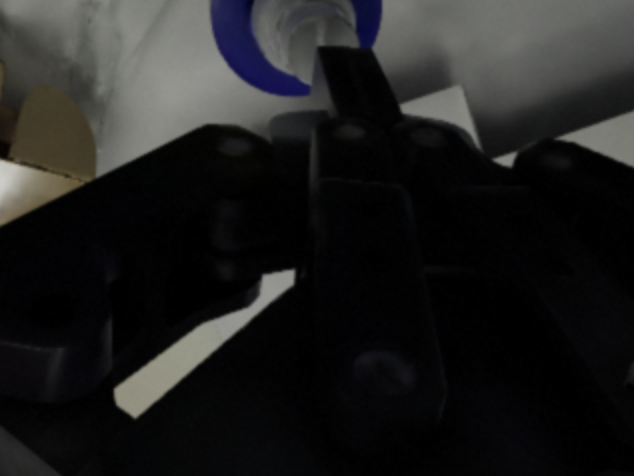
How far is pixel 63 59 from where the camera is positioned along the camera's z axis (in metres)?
0.355

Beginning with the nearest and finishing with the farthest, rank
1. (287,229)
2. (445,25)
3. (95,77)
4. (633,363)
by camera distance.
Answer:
(633,363)
(287,229)
(95,77)
(445,25)

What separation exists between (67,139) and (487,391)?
0.273 meters

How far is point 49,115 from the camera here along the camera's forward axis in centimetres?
32.1

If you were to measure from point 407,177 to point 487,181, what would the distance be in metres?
0.011

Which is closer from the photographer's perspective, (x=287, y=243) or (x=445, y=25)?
(x=287, y=243)

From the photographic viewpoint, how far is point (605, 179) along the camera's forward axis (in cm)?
12.3

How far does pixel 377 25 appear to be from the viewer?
0.789 feet

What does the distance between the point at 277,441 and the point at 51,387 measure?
2.4cm

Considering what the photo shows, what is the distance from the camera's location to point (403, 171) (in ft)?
0.405

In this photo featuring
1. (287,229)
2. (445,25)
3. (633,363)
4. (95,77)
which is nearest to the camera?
(633,363)

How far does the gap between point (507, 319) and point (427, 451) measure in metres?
0.025

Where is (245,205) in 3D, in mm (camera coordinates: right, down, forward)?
(-11, -5, 117)

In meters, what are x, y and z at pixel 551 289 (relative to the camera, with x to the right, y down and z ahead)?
(0.025, 0.005, 0.091)

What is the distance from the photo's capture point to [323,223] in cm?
9.6

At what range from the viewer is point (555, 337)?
8.6cm

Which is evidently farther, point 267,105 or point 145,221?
point 267,105

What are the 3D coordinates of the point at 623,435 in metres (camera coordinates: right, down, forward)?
(0.027, 0.017, 0.077)

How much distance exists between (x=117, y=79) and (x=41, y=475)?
311 millimetres

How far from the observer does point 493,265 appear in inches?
3.84

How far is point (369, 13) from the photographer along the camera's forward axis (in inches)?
9.34

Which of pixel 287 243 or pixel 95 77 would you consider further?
pixel 95 77

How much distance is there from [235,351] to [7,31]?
0.313 metres
